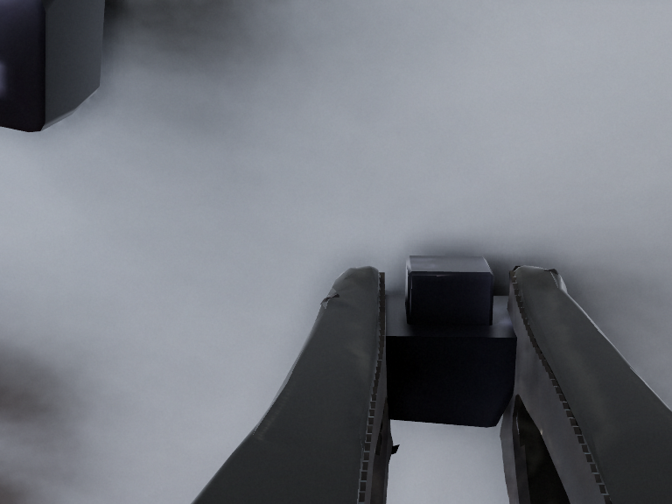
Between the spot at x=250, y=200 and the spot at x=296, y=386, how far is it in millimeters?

About 32 millimeters apart.

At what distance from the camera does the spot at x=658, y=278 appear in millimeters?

Somewhere near 114 millimeters.

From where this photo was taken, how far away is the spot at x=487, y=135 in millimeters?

I'd estimate 102 millimeters.

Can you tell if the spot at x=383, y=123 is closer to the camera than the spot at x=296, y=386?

no

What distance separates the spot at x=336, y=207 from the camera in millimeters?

I'd say 107 millimeters.

